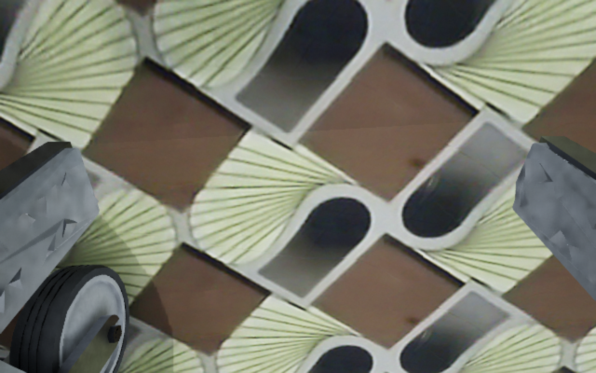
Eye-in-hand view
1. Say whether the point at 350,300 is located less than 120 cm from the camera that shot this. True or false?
true
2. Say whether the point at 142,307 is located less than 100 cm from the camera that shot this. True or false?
true
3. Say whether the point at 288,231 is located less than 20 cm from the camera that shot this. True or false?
false
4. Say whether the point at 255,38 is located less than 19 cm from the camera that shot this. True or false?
false
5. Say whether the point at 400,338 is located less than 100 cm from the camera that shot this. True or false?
true
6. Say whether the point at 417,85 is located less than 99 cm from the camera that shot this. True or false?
true
